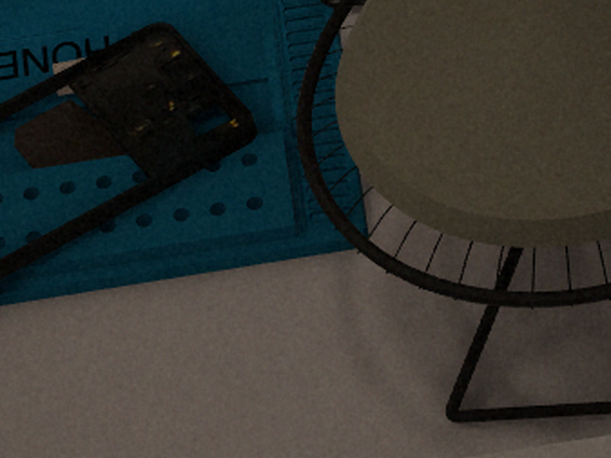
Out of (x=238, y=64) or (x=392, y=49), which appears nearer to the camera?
(x=392, y=49)

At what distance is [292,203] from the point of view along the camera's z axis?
1000 mm

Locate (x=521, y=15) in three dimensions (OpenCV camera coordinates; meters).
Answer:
(0.072, -0.072, 0.899)

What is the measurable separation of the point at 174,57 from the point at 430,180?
195 millimetres

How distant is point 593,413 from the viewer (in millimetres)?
938

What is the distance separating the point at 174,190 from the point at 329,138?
2.45 inches

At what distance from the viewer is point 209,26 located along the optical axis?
1061 mm

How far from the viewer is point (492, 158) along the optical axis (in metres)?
0.879

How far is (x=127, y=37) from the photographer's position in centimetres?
105.2

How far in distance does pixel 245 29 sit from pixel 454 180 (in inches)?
7.97

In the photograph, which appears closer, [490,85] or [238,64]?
[490,85]

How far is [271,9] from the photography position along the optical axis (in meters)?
1.061

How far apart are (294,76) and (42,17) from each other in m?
0.109

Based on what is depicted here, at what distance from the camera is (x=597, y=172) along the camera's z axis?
87.3 cm

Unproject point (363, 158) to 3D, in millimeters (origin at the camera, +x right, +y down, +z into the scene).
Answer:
(19, -24, 897)

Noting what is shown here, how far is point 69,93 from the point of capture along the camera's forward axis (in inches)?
41.21
